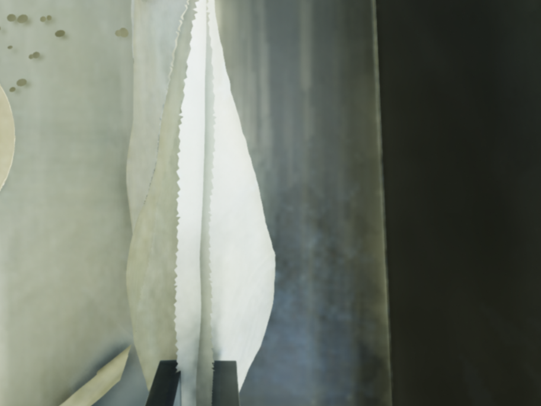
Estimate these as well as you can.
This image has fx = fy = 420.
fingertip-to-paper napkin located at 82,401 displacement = Left: 6.6 cm, down: 4.9 cm and forward: 9.0 cm.
